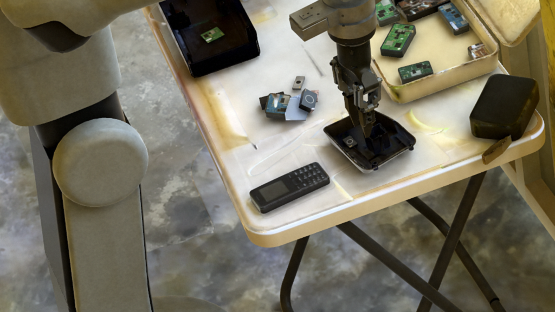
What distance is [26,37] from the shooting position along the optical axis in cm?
230.6

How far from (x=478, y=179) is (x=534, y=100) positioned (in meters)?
0.233

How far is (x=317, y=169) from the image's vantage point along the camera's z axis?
257.4 centimetres

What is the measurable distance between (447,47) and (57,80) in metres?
0.695

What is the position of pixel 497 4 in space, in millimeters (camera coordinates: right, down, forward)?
(362, -249, 2731)

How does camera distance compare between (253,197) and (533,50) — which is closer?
(253,197)

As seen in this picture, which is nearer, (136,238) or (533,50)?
(136,238)

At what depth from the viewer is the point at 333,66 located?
2462 mm

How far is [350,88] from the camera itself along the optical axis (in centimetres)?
244.9

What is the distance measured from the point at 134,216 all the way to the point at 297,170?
265 millimetres

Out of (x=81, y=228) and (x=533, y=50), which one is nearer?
(x=81, y=228)

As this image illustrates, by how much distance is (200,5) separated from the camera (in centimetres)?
297.0

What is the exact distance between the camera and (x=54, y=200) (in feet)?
8.389

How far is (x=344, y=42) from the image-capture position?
7.756 ft

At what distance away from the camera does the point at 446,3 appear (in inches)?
111.02

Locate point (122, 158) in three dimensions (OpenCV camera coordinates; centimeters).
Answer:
(-23.0, 0.4, 247.4)

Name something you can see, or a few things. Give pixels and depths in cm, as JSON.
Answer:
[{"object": "electronic module", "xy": [401, 37], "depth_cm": 277.0}, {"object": "black rounded box", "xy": [496, 106], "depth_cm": 256.9}, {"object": "black keypad phone", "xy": [308, 179], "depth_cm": 256.1}, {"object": "grey shield plate", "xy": [296, 114], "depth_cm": 268.2}]

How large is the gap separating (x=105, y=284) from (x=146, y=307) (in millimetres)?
96
